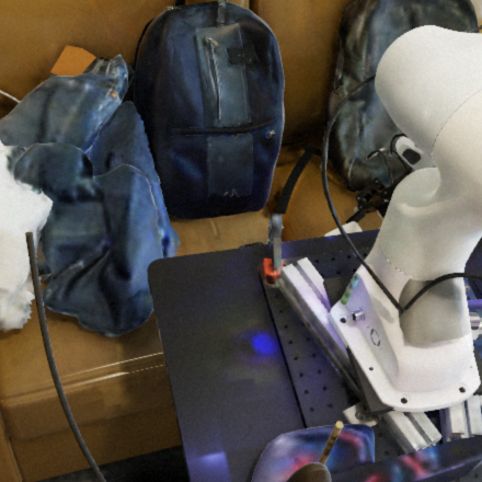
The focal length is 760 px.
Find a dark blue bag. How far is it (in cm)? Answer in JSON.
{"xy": [185, 80], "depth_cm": 137.5}
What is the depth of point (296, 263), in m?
1.126
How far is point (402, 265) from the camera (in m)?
0.889
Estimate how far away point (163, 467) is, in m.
1.679
